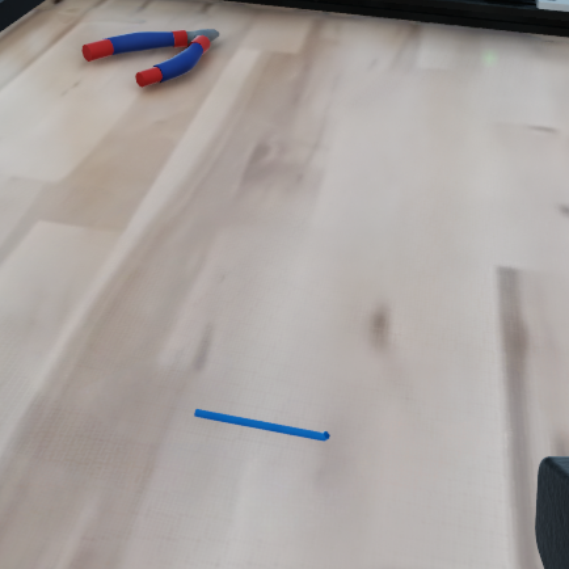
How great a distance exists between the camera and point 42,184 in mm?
411

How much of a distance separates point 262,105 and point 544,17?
9.99 inches

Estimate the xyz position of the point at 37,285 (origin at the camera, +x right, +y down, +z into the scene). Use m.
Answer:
(-0.106, -0.001, 0.347)

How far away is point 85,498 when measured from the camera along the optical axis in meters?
0.265

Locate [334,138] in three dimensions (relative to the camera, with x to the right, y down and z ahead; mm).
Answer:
(29, -85, 462)

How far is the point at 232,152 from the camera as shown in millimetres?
444

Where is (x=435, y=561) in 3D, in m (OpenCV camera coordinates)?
(0.045, 0.082, 0.253)

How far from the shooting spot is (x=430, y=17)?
616mm

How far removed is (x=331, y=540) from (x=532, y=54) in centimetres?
43.5

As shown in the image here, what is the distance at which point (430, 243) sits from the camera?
38.3 cm

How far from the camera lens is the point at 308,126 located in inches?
18.61

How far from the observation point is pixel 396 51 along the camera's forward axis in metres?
0.570

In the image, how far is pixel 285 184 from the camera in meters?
0.420

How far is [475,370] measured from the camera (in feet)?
1.043

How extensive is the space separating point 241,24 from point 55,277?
32.4 centimetres

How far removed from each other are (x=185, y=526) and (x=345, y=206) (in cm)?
19.5
